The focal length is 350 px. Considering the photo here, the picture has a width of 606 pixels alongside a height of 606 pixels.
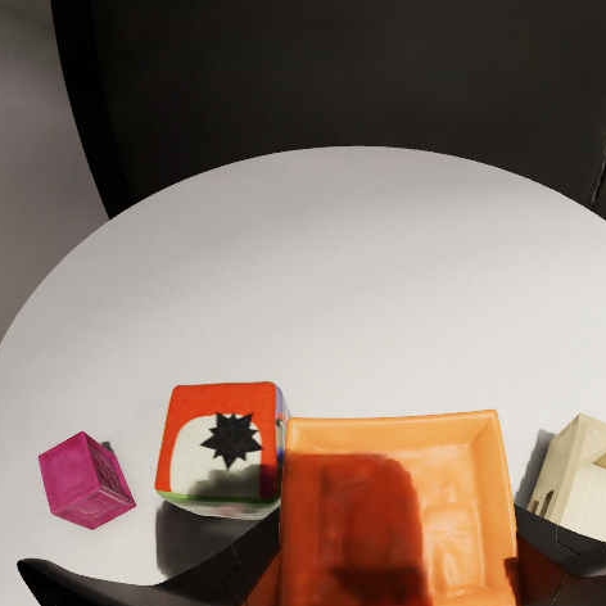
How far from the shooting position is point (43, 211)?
0.678 m

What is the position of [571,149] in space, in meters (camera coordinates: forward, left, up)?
(0.649, -0.703, 0.396)

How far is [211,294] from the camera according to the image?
401mm

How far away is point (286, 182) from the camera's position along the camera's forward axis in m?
0.590

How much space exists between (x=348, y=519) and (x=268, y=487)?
0.114 meters

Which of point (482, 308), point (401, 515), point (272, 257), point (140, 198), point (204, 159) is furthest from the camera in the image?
point (140, 198)

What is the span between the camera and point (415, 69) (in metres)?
0.623

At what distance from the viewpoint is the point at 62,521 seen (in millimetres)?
216

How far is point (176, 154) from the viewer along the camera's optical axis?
2.915 feet

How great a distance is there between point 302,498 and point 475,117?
34.33 inches

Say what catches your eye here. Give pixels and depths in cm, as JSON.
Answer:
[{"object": "orange block", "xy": [423, 528], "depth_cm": 6.4}, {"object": "pink block", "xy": [94, 492], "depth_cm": 19.2}]

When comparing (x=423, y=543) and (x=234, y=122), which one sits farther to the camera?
(x=234, y=122)

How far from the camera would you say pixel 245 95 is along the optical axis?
2.428ft

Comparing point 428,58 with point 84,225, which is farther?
point 84,225

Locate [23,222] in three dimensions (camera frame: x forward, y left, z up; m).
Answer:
(0.622, 0.669, 0.160)

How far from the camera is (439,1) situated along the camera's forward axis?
493 mm

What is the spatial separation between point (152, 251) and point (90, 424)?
0.274 metres

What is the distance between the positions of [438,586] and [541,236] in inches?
19.99
